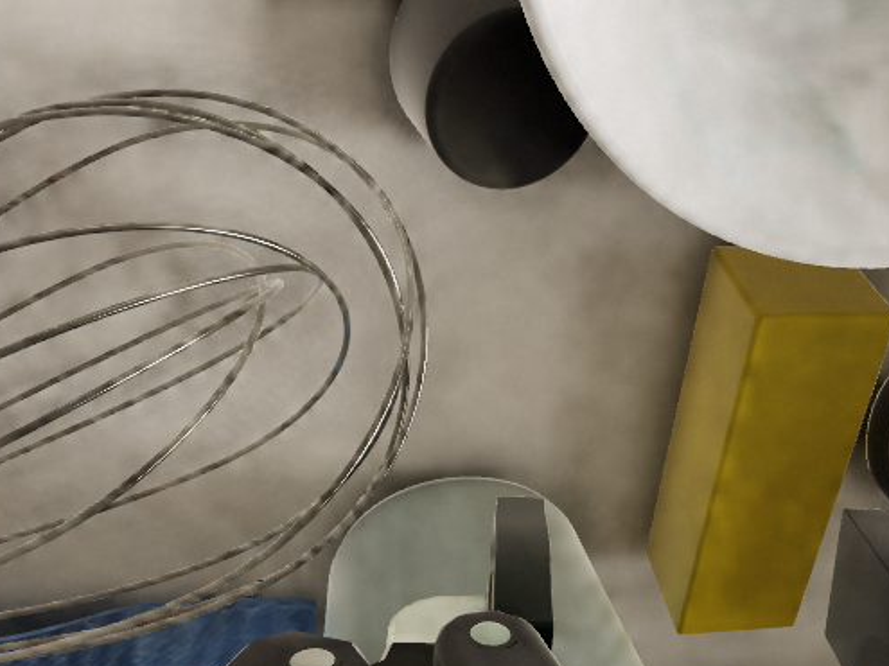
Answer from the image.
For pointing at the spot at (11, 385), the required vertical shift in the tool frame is up.
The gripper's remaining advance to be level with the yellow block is 5.4 cm.
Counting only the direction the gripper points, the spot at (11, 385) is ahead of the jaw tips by 5.0 cm.
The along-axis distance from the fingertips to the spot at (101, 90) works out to 3.7 cm.
